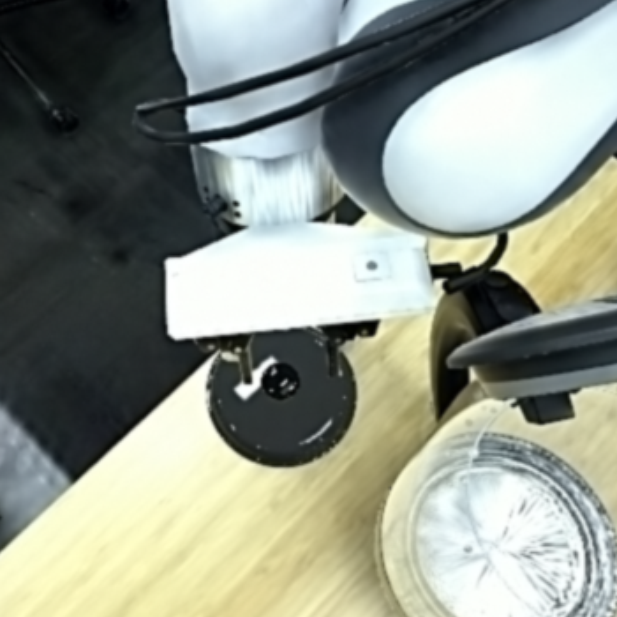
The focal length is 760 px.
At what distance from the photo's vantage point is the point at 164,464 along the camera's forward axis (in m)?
0.600

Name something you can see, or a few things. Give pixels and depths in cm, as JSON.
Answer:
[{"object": "glass kettle", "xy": [527, 480], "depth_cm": 56.2}]

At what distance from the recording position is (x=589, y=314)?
28.7 cm

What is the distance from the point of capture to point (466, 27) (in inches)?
9.36

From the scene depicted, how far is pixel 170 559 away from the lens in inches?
22.56

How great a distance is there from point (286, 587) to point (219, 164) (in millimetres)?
334

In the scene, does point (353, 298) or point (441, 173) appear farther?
point (353, 298)

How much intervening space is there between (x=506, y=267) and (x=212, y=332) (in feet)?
1.204

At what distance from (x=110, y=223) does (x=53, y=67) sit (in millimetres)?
472

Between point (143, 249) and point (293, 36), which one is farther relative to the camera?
point (143, 249)

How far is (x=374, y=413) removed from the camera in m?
0.620

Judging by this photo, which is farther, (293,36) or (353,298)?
(353,298)

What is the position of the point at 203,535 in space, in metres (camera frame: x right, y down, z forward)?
(-0.081, 0.171, 0.581)

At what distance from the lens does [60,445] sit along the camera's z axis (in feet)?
4.563

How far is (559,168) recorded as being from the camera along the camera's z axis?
272 millimetres

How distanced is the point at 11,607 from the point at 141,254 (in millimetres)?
1054

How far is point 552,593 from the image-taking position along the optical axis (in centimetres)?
53.5

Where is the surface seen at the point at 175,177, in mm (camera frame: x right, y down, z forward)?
(-292, -288, 1623)
